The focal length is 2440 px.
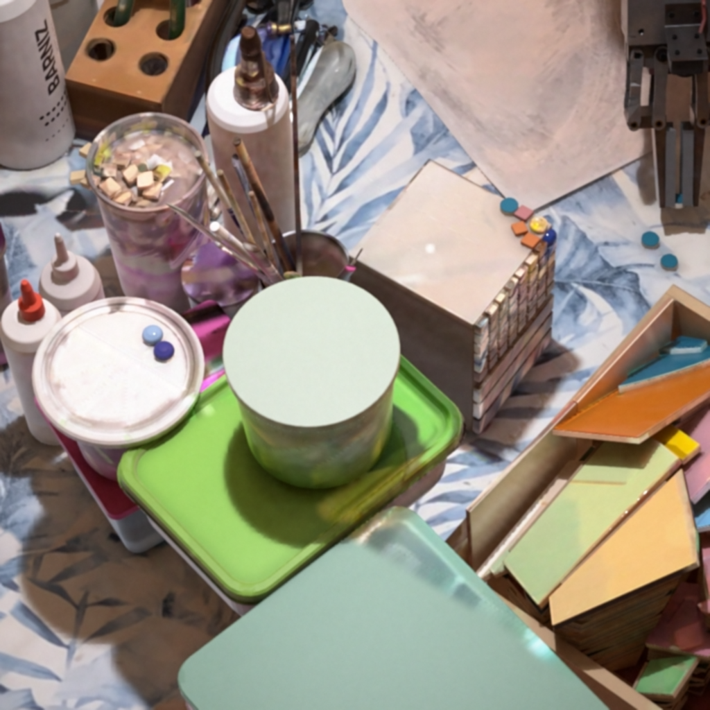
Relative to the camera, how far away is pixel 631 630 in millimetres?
1606

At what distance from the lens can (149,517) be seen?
157.0 cm

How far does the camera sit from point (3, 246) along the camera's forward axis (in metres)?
1.710

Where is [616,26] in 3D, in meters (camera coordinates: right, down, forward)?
(0.212, -0.267, 1.986)

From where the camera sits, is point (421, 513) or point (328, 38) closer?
point (421, 513)

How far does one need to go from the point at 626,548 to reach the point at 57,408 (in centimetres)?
38.2

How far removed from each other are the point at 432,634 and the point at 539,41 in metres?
0.641

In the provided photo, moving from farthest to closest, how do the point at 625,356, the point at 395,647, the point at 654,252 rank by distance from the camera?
the point at 654,252, the point at 625,356, the point at 395,647

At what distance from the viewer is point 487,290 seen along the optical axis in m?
1.679

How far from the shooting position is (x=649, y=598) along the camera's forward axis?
1571 millimetres

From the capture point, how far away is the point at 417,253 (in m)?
1.697

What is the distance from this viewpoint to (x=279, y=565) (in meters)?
1.543

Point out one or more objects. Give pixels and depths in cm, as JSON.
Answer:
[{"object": "pale yellow-orange tile", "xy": [638, 557], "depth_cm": 157.5}, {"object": "green lidded tub", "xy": [319, 403], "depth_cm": 149.3}, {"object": "green tile", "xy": [661, 670], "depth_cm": 159.9}]

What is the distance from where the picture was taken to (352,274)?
67.61 inches

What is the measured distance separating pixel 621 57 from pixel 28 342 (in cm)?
57.5

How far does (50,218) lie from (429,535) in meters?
0.507

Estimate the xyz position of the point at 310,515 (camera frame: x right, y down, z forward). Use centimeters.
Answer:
(-2.8, 10.3, 156.1)

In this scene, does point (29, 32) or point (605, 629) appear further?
point (29, 32)
